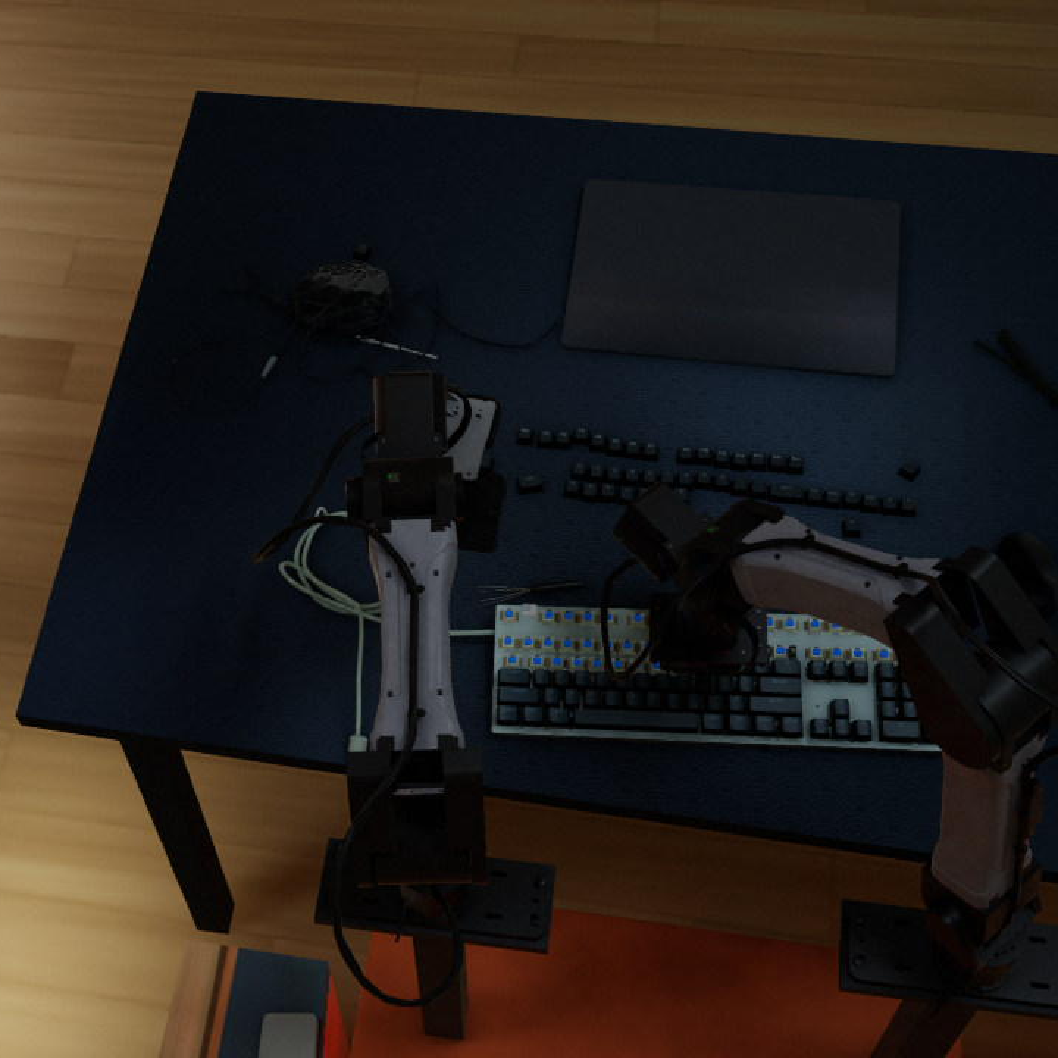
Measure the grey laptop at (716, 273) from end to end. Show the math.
Real span ≈ 35.4 cm
Endpoints: (573, 261), (897, 290)
Span in the image = √((897 - 573)² + (290 - 261)²) = 325 px
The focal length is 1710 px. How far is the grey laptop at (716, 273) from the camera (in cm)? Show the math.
Distance from the camera = focal length × real span / span in the image = 1710 × 35.4 / 325 = 186.3 cm
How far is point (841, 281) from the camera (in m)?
1.889
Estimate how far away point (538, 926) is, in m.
1.511
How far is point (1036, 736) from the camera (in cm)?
121.1
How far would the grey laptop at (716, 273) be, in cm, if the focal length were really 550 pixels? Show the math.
Distance from the camera = focal length × real span / span in the image = 550 × 35.4 / 325 = 59.9 cm
